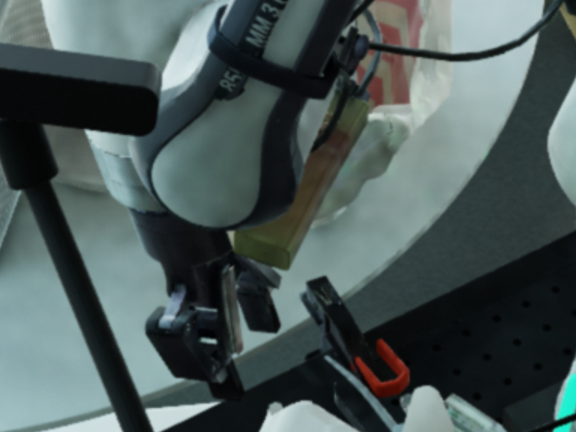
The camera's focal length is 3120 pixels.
1. What's the distance from my viewpoint to the spot at pixel (212, 252) in feet? Roughly is fine.
6 ft
2. Could you tell me how far apart the spot at pixel (212, 252) and the spot at pixel (96, 174) really are in feet? Roughly is fine.
1 ft
3. How far away from the viewer does the spot at pixel (182, 165) sit in feet? Roughly is fine.
6 ft
4. How far away does the spot at pixel (443, 42) sit from the point where this was shot in feet? Roughly is fine.
7 ft
5. How distant is the spot at pixel (560, 254) from the spot at pixel (213, 269) in feet? Roughly is fine.
1 ft
6. Is the spot at pixel (560, 254) out past 10 ft from the camera?
no
7. Check: the spot at pixel (96, 174) nearer than 5.4 ft to camera?
no
